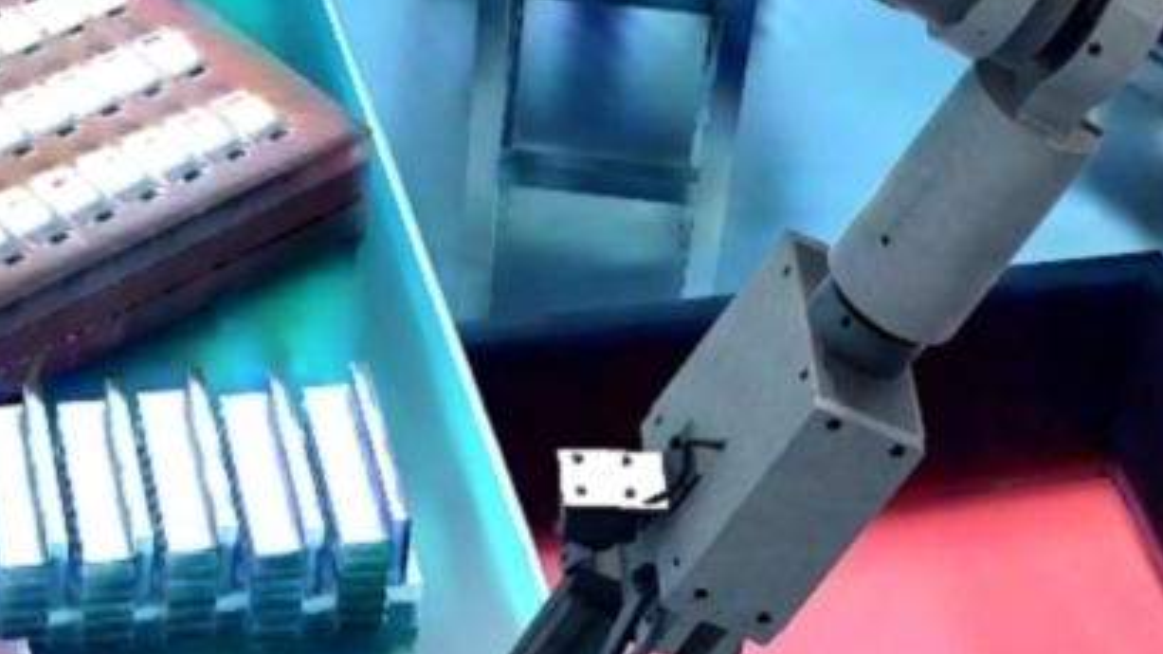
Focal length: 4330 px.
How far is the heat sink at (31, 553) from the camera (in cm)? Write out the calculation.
True size ≈ 10.4 cm
Opposite edges: (8, 407), (47, 653)
Size in the image = √((47 - 8)² + (653 - 407)²) = 249 px
Distance from the camera = focal length · true size / size in the image = 4330 · 10.4 / 249 = 180.9 cm
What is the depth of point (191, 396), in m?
1.716
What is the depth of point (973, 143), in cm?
129.8
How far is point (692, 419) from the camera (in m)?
1.399
